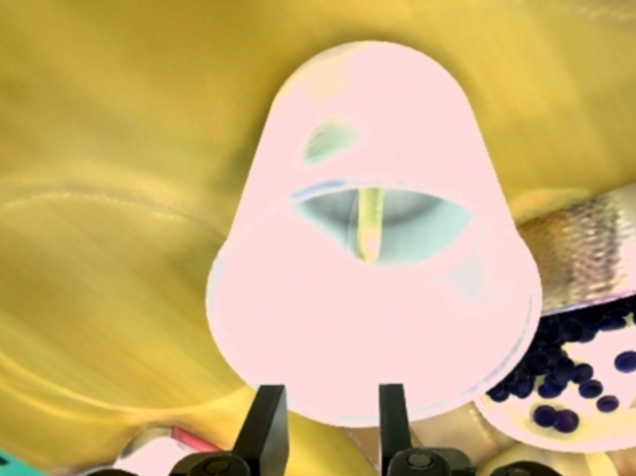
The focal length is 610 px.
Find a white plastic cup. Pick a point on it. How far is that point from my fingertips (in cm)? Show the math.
Where the fingertips would meet: at (333, 418), depth ~ 16.4 cm
White plastic cup: at (421, 332), depth ~ 27.6 cm
Forward = object depth - fingertip depth = 27.6 - 16.4 = 11.2 cm
Right of the fingertips ~ 3.2 cm
Down from the fingertips ~ -1.1 cm
Total distance = sqrt(forward**2 + right**2 + down**2) = sqrt(11.2**2 + 3.2**2 + (-1.1)**2) = 11.7 cm
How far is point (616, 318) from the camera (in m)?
0.369
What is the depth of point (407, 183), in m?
0.177
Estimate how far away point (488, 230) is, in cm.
27.2
